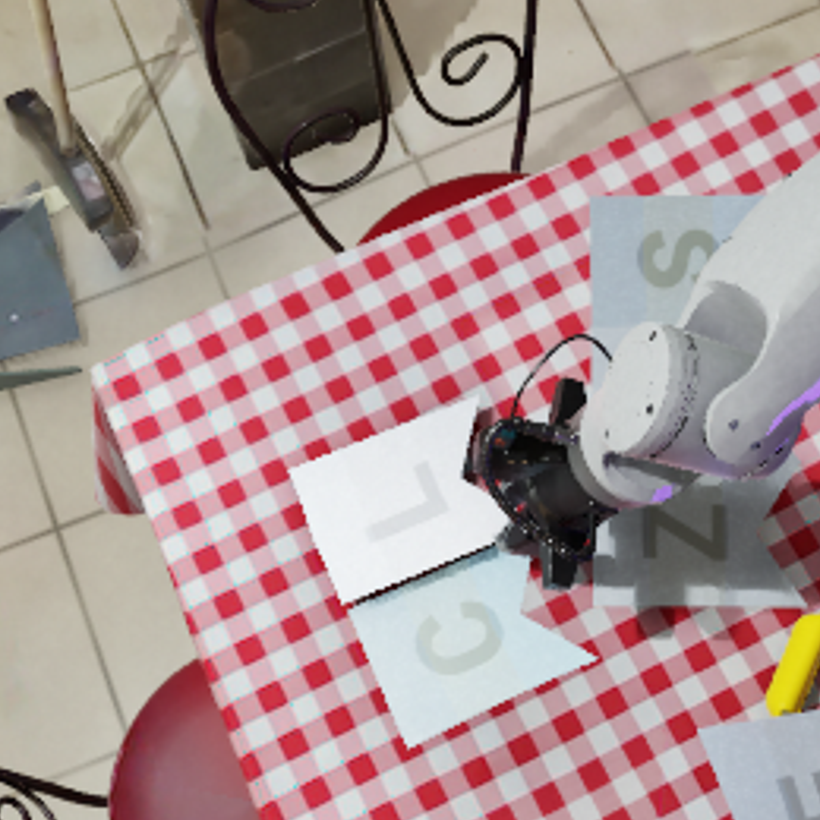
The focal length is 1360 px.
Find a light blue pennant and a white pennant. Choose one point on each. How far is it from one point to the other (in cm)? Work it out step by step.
Light blue pennant: pixel (471, 648), depth: about 102.1 cm
White pennant: pixel (421, 515), depth: about 102.9 cm
Gap across the image: about 10.7 cm
Depth gap = 102.9 - 102.1 = 0.8 cm
Straight-line distance = sqrt(gap across the image^2 + depth gap^2) = sqrt(10.7^2 + 0.8^2) = 10.7 cm
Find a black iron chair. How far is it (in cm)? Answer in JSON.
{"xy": [462, 184], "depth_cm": 143.0}
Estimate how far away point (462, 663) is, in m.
1.02
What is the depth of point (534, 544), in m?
0.94
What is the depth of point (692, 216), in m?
1.10
